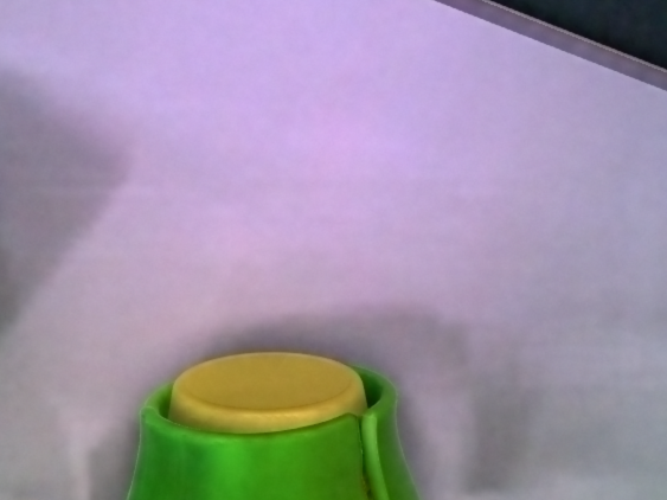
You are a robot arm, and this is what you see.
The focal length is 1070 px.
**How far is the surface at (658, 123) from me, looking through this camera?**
Looks like 16 cm.

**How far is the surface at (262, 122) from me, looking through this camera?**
Looks like 15 cm.

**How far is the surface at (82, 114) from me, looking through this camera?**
Looks like 15 cm.

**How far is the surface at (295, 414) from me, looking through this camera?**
Looks like 13 cm.

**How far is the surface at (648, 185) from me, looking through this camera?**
Looks like 16 cm.

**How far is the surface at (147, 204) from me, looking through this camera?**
Looks like 15 cm.

